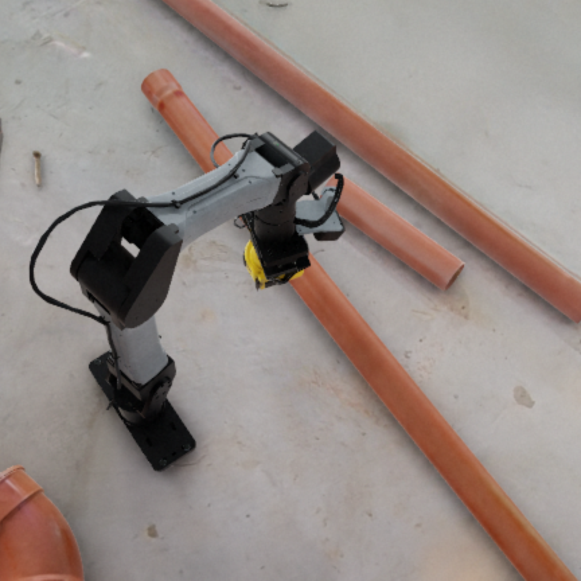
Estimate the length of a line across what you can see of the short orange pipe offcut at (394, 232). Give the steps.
Physical span ≈ 5.6 cm
Opposite edges: (384, 248), (404, 220)
Apparent span = √((404 - 384)² + (248 - 220)²) = 34 px
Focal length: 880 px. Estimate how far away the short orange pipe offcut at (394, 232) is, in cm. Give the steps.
Distance = focal length · physical span / apparent span = 880 · 5.6 / 34 = 144.9 cm
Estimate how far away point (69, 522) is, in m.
1.24
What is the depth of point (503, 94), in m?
1.65
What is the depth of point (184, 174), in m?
1.52
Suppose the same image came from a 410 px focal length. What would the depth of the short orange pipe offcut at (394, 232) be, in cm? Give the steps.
Distance = focal length · physical span / apparent span = 410 · 5.6 / 34 = 67.5 cm
